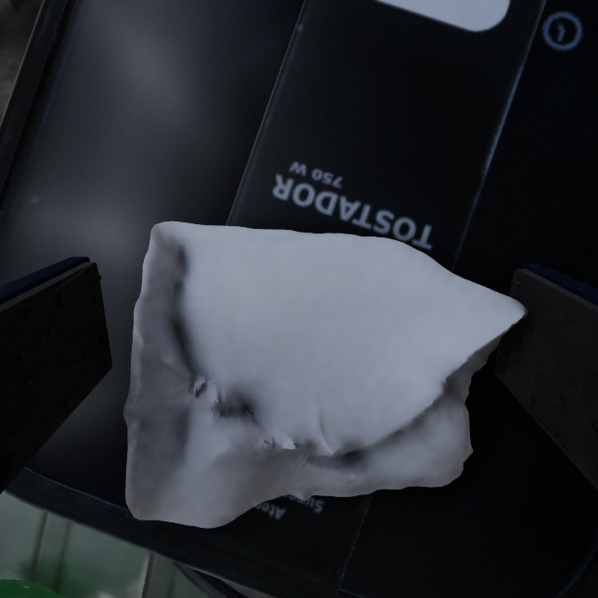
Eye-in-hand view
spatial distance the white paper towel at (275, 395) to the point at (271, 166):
61 mm
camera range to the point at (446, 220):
110 mm
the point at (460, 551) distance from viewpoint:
112 mm
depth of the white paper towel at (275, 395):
90 mm
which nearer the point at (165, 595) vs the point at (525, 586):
The point at (525, 586)
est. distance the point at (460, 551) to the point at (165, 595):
145 mm
